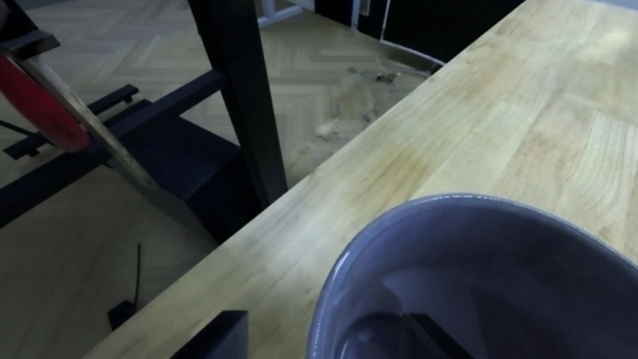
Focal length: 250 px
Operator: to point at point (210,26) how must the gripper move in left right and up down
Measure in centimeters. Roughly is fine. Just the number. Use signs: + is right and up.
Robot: (-14, 27)
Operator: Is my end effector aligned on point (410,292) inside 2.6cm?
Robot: no
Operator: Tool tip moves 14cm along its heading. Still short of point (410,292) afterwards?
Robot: no
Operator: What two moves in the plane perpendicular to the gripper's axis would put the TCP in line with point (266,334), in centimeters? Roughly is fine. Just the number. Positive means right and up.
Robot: (-4, -4)
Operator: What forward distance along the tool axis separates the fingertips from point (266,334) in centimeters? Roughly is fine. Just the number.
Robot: 10
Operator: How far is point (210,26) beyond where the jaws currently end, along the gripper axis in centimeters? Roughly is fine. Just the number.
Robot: 22
